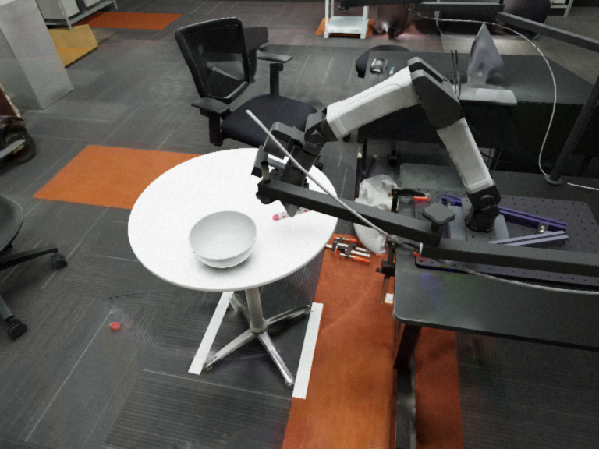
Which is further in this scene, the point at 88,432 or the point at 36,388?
the point at 36,388

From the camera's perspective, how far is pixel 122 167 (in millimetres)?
2618

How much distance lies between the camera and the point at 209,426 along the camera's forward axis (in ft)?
4.64

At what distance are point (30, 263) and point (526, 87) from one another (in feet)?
8.04

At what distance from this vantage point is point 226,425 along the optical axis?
1417 mm

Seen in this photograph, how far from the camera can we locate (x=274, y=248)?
103.6 cm

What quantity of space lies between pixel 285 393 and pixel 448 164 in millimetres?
1762

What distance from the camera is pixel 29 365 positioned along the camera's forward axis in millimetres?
1609

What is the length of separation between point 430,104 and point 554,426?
1288mm

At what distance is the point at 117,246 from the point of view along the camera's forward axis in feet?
6.84

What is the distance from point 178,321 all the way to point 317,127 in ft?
4.09

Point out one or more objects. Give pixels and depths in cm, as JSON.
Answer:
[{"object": "gray bowl", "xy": [228, 244], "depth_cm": 104.5}, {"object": "screw clamps", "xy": [341, 248], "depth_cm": 198.4}, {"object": "office chair", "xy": [201, 46], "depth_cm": 194.6}]

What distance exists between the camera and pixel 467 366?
5.070ft

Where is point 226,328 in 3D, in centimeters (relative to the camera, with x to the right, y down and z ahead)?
(-31.3, 44.7, 170.5)

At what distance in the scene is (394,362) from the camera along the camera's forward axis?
1466 mm

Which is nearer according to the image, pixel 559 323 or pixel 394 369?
pixel 559 323

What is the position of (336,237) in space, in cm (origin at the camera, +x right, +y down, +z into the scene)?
(19.4, 6.7, 208.1)

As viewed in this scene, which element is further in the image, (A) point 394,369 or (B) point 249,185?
(A) point 394,369
